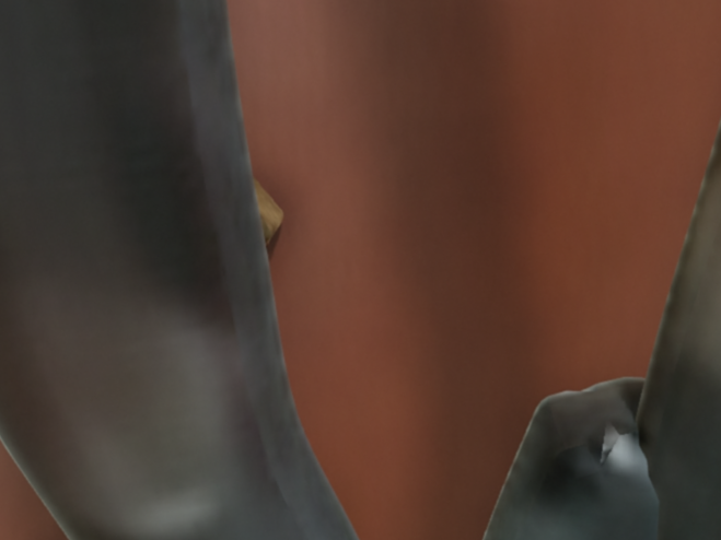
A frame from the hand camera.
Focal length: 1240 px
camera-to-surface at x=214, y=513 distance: 72 millimetres
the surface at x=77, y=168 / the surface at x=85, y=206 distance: 2 millimetres
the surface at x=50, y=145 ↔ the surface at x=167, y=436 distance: 18 millimetres
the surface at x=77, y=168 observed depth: 62 millimetres
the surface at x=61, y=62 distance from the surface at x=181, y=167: 8 millimetres
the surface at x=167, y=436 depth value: 69 millimetres
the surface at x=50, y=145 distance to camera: 62 millimetres
